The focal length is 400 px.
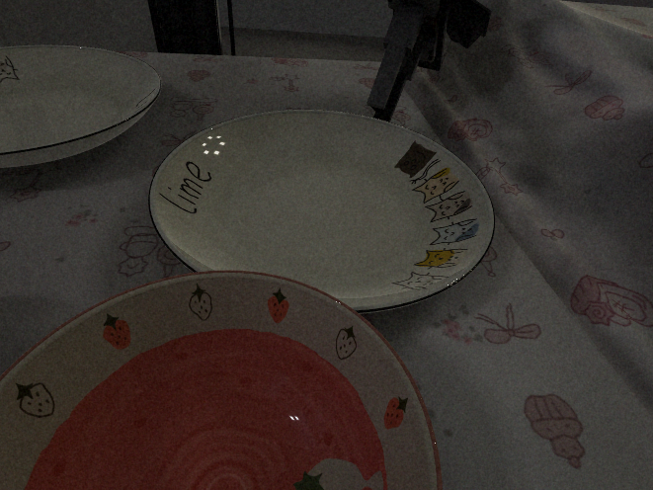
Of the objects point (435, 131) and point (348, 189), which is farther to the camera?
point (435, 131)

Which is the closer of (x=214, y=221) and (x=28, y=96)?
(x=214, y=221)

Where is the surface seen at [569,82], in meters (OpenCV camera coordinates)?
(0.201, -0.134, 0.333)

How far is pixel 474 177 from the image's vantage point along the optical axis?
0.26 metres

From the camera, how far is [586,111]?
0.30 metres

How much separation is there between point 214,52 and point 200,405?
93.5 centimetres

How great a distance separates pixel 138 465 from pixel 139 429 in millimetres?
12

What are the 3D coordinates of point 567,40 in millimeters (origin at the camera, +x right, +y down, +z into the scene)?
(214, -182, 361)

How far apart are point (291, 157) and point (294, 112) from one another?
38 millimetres

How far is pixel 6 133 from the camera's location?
30.6cm

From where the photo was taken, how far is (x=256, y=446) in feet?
0.49

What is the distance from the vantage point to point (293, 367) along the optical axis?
15.7 cm

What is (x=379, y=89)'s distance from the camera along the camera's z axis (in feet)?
0.98

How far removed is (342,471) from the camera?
136mm

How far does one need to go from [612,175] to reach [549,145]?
0.06m

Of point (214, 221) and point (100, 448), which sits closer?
point (100, 448)

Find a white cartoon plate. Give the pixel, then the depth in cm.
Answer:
(292, 204), 26.9 cm

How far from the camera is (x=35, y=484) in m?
0.11
